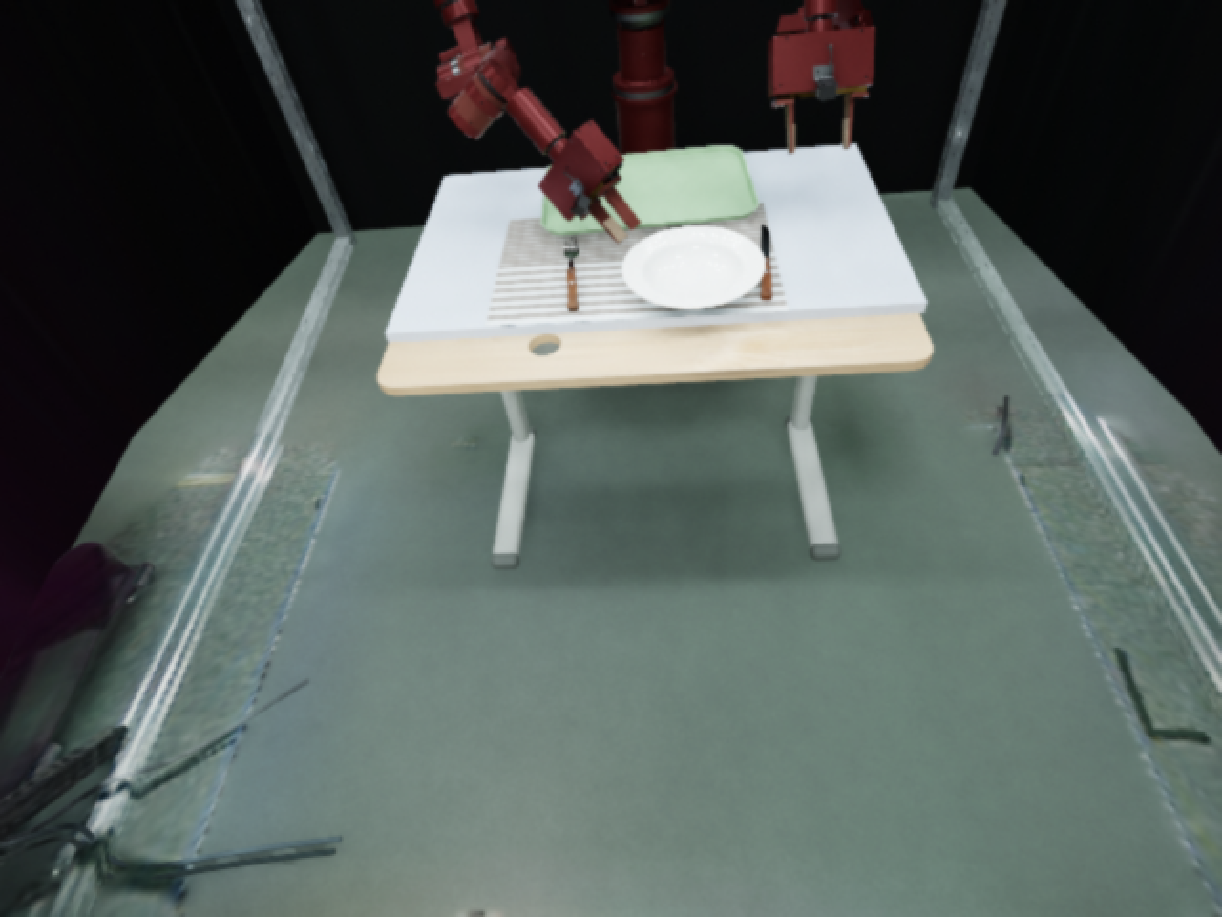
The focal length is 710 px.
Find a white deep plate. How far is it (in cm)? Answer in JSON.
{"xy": [711, 277], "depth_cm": 109.1}
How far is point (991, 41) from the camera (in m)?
2.014
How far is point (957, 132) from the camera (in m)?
2.208
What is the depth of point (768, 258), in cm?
110.2
